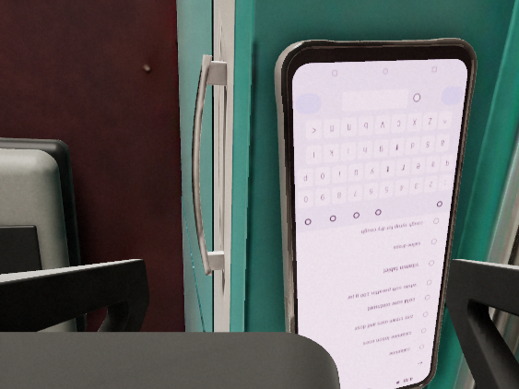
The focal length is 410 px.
you're the gripper. is the smartphone located at 379,327 less than 200 mm from your fingertips?
Yes
Does the extended centerline of the gripper come within 49 mm of the point at 408,313?
No
hand lined up w/ the point at 399,220 to within 20 mm?
No
Quick one: fingertip distance to the point at 229,206?
152 mm
How far does the arm still need to advance before the fingertips are even with the point at 399,220?
51 mm
